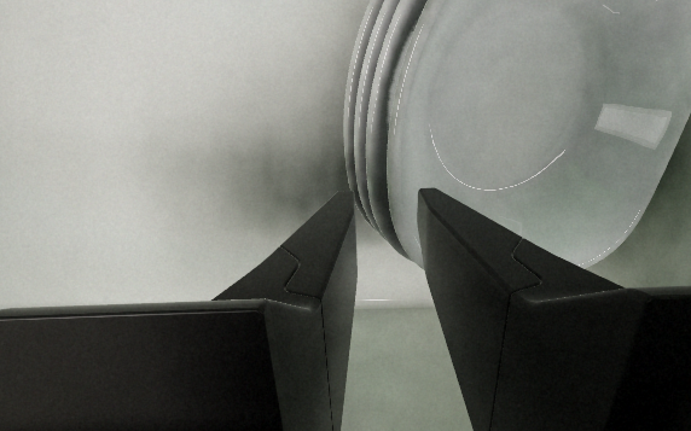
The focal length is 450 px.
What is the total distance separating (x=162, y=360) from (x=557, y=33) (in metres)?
0.172

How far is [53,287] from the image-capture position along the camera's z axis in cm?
16.1

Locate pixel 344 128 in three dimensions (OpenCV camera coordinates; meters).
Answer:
(0.000, -0.028, 0.143)

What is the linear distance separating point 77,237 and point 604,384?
16.3cm

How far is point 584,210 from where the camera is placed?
7.13 inches

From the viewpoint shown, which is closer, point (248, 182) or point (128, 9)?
point (128, 9)

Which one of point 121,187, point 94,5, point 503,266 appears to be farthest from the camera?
point 121,187

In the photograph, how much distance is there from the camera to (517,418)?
2.46 inches

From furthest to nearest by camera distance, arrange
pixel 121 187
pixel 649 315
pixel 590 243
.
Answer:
1. pixel 590 243
2. pixel 121 187
3. pixel 649 315

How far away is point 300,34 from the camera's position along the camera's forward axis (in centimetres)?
15.4

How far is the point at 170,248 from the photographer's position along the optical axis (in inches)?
6.72

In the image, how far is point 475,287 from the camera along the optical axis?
7.2 cm

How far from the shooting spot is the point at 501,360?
0.214ft

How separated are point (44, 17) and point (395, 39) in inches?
3.99

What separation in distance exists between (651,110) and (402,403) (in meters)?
0.147

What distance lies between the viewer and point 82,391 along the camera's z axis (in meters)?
0.041

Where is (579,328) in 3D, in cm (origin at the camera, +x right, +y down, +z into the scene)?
(2.3, 1.1, 4.5)

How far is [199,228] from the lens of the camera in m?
0.172

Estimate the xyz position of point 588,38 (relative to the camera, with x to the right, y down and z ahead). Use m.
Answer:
(0.091, -0.067, 0.164)

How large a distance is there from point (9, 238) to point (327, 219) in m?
0.123

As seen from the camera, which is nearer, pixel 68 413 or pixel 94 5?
pixel 68 413

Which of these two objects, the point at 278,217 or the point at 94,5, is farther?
the point at 278,217

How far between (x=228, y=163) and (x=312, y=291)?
11.4 centimetres
